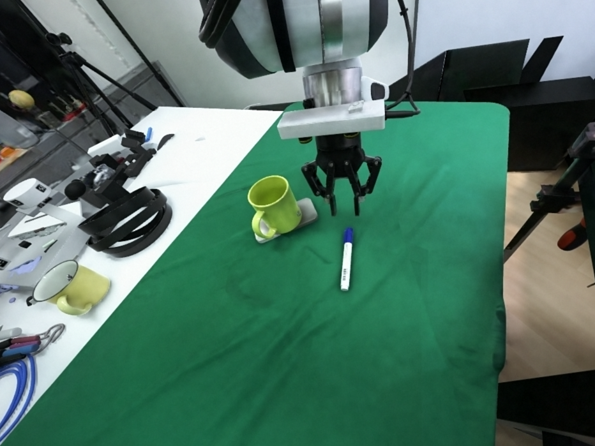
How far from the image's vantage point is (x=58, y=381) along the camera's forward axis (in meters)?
0.507

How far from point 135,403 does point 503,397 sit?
29.76 inches

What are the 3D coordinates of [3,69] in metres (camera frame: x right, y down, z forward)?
(-1.301, -0.700, 1.283)

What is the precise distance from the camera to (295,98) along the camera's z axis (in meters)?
1.650

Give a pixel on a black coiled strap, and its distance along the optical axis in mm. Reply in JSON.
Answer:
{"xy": [135, 249], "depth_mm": 689}

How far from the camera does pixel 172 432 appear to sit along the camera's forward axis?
0.382 meters

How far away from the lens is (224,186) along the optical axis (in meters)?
0.718

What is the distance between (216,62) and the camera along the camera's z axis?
164.8 cm

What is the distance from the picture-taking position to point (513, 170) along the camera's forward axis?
1.202 meters

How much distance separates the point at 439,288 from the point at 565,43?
1.505 meters

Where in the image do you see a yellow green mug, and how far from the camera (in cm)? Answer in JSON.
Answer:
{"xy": [283, 203], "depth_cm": 46.7}

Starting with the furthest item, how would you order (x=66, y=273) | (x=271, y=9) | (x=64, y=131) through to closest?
(x=64, y=131), (x=66, y=273), (x=271, y=9)

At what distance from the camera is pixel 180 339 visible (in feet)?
1.542

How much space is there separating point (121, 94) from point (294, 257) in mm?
1740

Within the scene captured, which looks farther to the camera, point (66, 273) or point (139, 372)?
point (66, 273)

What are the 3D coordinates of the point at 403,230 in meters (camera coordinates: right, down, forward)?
(0.221, 0.013, 0.446)

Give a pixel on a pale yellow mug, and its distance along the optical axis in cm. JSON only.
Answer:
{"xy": [60, 294], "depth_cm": 56.8}

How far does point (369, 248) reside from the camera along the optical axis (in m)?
0.449

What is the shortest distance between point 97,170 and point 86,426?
2.590ft

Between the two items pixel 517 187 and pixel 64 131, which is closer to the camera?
pixel 517 187
